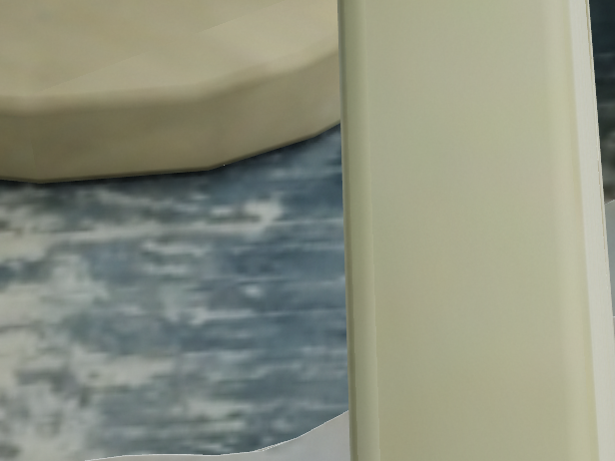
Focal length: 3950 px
3D dist the spot at [264, 31] to the spot at [324, 205]: 38 millimetres.
camera range to the spot at [324, 205]: 793 millimetres.
nearest pick (the spot at [553, 23], the spot at [201, 327]): The spot at [553, 23].
d(the spot at [224, 84], the spot at [84, 78]): 29 millimetres.
the spot at [40, 190] camera distance: 807 millimetres.
camera-to-spot at [264, 31] distance: 802 millimetres.
viewer distance to the spot at [224, 84]: 792 millimetres.
distance between the spot at [553, 23] and the spot at [201, 327]: 390 millimetres.
